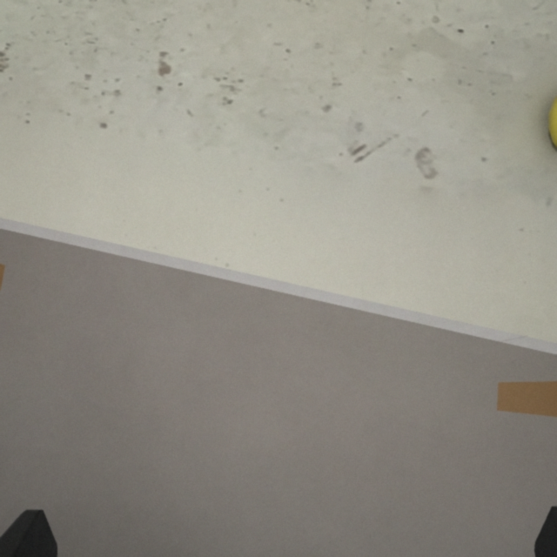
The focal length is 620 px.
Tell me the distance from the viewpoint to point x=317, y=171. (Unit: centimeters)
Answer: Its depth is about 26.1 centimeters.
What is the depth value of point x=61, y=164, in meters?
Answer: Close to 0.261 meters.
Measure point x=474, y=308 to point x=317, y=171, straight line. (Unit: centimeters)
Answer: Just about 8.6 centimeters.
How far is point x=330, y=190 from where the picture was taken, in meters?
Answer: 0.259 meters or so.
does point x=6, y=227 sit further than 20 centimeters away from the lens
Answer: Yes.
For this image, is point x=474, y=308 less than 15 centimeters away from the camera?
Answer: No.
